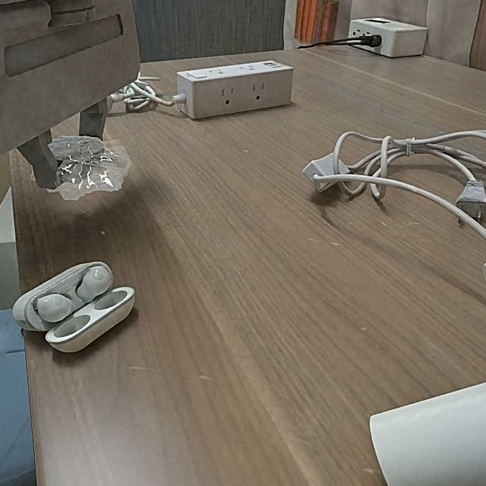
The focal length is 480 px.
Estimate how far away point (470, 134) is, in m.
0.418
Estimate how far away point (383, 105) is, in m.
0.638
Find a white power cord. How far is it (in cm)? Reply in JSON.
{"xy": [128, 90], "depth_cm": 67.3}
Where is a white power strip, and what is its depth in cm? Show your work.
Location: (198, 92)
Opposite edges: (172, 97), (292, 82)
Size in the image = sqrt((292 - 172)^2 + (97 - 82)^2) = 121 px
True size ≈ 16.0 cm
Distance from the camera = focal length * true size / size in the image = 480 * 16.0 / 121 = 63.5 cm
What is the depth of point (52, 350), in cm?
27.2
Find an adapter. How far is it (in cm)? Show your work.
Location: (84, 172)
Opposite edges: (58, 167), (128, 168)
Size in the image = sqrt((128 - 58)^2 + (168 - 167)^2) = 70 px
True size ≈ 5.0 cm
Distance from the camera = focal length * true size / size in the image = 480 * 5.0 / 70 = 34.3 cm
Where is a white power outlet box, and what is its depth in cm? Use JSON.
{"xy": [398, 40], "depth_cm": 84.9}
